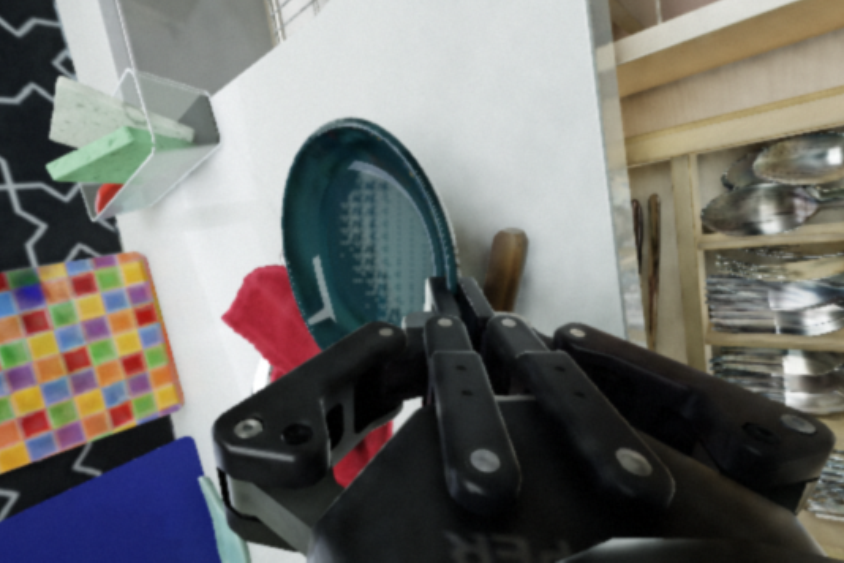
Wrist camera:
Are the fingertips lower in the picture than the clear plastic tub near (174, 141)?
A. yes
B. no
A. yes

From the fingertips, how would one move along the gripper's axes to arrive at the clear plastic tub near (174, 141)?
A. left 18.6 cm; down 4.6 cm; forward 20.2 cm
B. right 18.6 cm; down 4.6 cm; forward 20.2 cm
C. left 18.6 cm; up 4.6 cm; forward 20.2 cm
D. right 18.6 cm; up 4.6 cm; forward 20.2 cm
C. left 18.6 cm; up 4.6 cm; forward 20.2 cm

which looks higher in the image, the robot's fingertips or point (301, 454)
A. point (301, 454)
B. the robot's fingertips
B. the robot's fingertips

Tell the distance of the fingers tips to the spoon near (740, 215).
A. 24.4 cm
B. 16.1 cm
A. 24.4 cm

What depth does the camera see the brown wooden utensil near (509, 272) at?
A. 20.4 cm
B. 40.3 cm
A. 20.4 cm

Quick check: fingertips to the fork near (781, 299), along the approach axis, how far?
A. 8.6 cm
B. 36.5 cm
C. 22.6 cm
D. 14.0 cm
A. 8.6 cm

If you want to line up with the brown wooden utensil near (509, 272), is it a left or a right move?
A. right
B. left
A. right

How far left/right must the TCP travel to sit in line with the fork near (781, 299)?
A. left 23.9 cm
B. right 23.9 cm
B. right 23.9 cm

